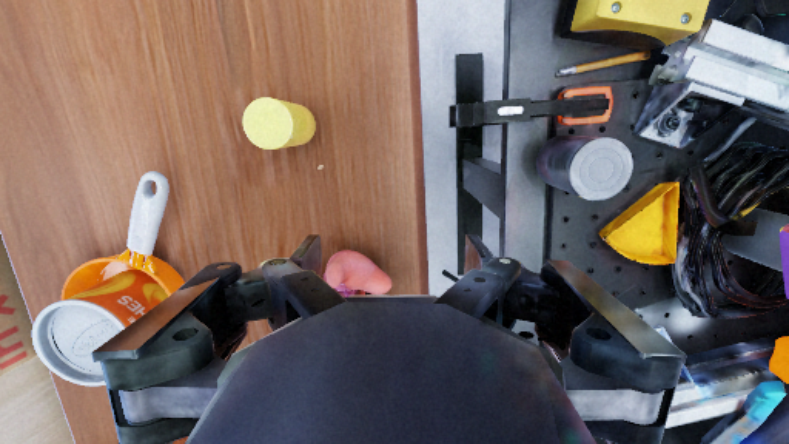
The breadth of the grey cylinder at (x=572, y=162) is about 1.7 inches.
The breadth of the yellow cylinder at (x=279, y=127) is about 1.0 inches.
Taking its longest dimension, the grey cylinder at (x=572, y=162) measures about 2.7 inches.
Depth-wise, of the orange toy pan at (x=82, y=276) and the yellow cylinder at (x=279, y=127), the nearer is the yellow cylinder.
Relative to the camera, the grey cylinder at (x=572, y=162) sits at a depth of 9.7 inches.
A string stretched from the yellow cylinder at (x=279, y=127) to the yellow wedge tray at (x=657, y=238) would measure 12.8 inches.
